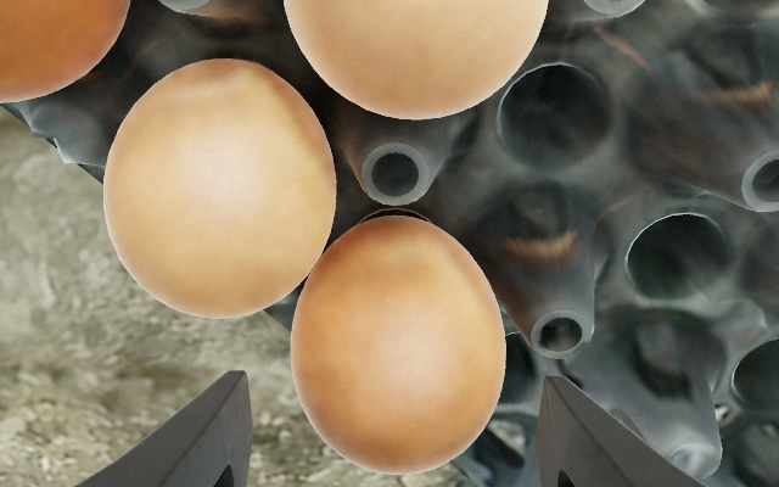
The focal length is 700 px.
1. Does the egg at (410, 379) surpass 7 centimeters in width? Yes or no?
no
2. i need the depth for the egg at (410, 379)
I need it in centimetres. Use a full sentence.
The camera is separated from the egg at (410, 379) by 11.0 centimeters.
